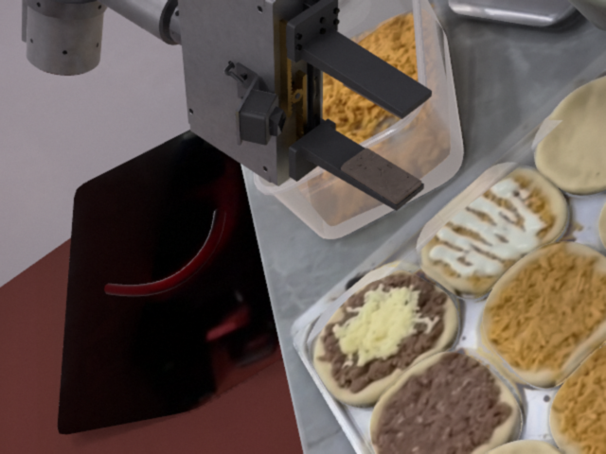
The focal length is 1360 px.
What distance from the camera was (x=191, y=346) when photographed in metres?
2.487

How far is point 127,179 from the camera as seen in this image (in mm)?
2604

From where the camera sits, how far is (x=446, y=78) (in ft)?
3.416

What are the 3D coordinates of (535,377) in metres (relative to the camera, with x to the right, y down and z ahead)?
(0.141, 0.092, 0.827)

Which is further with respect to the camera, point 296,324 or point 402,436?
point 296,324

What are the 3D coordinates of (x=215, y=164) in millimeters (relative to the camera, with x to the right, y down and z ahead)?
(-160, -115, 2495)

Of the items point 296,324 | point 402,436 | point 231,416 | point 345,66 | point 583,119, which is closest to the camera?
point 345,66

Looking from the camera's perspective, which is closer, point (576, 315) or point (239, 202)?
point (576, 315)

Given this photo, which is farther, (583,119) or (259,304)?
(259,304)

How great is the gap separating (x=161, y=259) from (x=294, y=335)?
5.083 ft

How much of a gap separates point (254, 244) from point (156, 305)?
23.2cm

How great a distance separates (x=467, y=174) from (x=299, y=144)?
0.187 metres

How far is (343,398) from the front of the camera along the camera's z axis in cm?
91.6

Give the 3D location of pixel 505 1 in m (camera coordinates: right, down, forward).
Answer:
(0.159, -0.177, 1.069)

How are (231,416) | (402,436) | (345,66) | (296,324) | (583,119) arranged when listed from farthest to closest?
1. (231,416)
2. (296,324)
3. (583,119)
4. (402,436)
5. (345,66)

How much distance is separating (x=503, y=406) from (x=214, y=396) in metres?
1.695

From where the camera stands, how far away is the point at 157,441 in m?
2.516

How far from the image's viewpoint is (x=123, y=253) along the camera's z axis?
257.8 centimetres

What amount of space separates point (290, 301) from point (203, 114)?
0.633ft

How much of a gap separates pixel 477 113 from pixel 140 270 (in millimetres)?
1592

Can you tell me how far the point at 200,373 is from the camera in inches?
97.71

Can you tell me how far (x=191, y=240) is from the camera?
8.196 feet

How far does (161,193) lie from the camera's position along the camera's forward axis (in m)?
2.547
